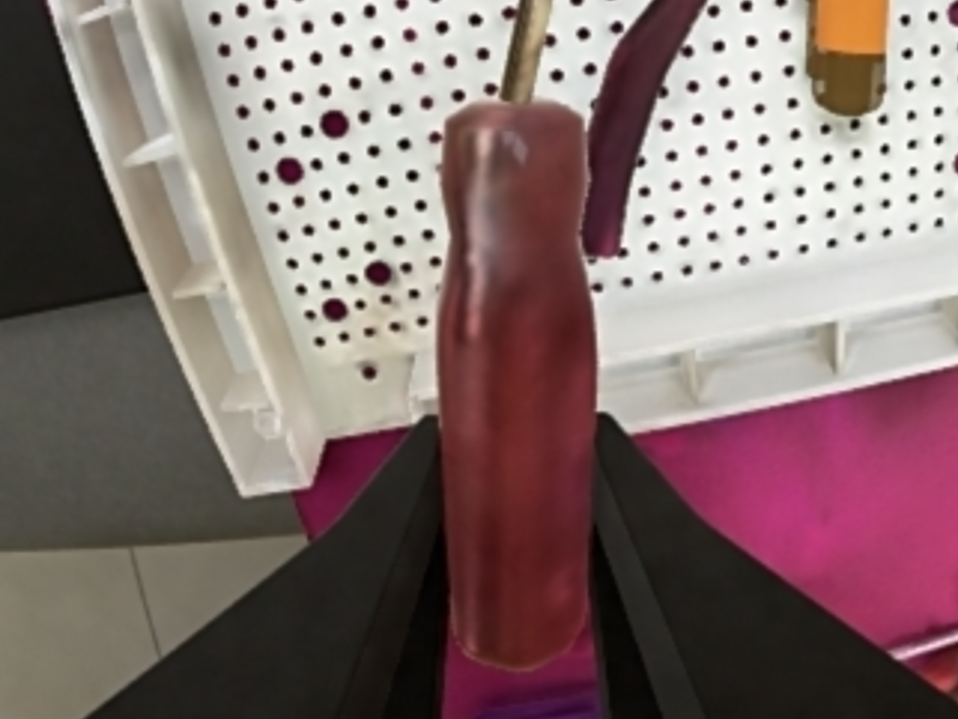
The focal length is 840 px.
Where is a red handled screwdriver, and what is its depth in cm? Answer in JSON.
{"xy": [535, 314], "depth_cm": 8.7}
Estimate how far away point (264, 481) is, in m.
0.15
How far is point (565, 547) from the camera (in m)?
0.10
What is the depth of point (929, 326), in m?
0.15
